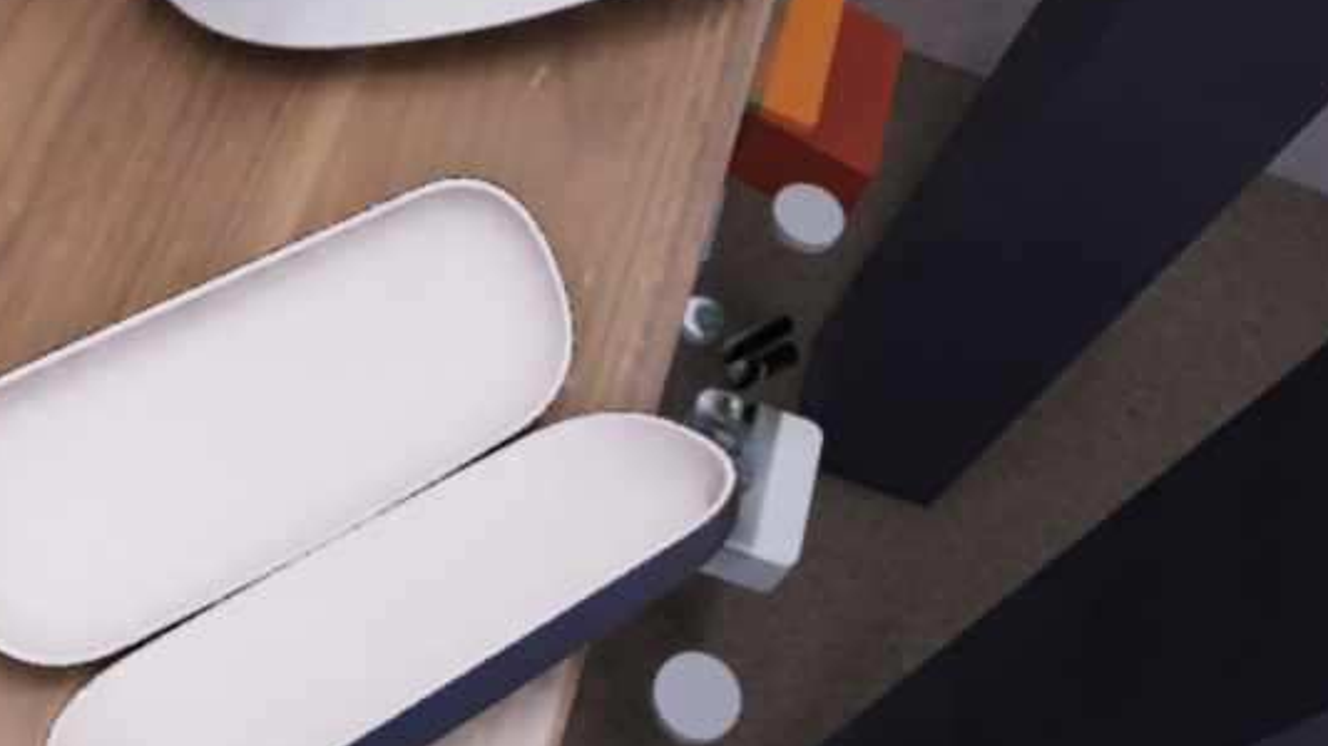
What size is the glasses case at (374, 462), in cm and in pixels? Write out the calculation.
Actual size ≈ 15.1 cm
Endpoints: (36, 666), (574, 343)
Apparent size = √((574 − 36)² + (666 − 343)²) = 628 px
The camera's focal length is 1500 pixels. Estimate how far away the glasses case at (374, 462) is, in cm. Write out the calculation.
Distance = focal length × actual size / apparent size = 1500 × 15.1 / 628 = 36.1 cm
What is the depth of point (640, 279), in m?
0.420
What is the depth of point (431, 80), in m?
0.442
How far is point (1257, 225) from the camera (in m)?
1.660
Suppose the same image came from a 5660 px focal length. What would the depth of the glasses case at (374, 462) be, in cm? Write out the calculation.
Distance = focal length × actual size / apparent size = 5660 × 15.1 / 628 = 136.1 cm
